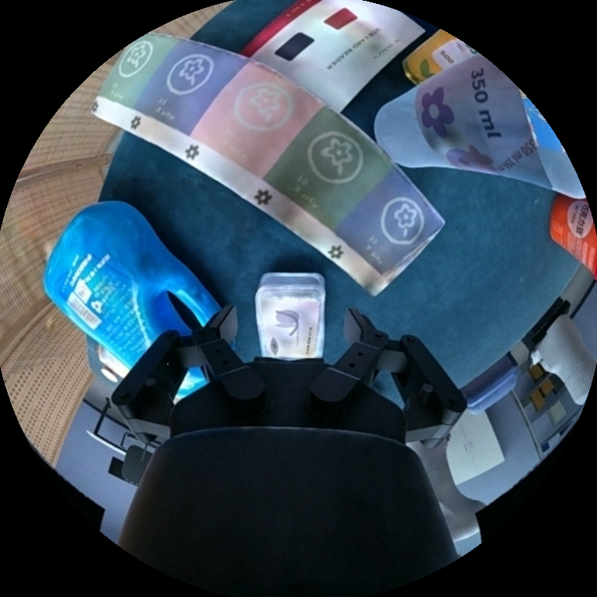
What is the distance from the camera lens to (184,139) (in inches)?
3.27

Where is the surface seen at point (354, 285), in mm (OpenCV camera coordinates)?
(54, -13, 198)

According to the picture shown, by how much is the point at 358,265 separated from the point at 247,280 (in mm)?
106

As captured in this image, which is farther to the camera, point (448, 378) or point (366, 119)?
point (366, 119)

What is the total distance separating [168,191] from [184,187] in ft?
0.056

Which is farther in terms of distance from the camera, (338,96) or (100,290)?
(100,290)

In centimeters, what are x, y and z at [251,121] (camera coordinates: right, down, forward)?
(-2.5, -9.2, 8.1)

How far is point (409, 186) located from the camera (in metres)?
0.102

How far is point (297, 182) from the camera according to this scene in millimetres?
104

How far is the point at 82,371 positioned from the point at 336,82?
113.3cm

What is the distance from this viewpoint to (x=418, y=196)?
104 mm

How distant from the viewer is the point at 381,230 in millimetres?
117

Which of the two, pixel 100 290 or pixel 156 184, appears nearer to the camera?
pixel 100 290

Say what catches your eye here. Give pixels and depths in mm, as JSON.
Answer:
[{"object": "blue detergent bottle", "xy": [110, 243], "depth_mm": 105}]

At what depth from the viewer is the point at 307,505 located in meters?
0.017

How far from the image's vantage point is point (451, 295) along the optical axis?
0.677ft

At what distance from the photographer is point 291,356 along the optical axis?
0.210 metres

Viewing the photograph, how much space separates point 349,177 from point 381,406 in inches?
4.41
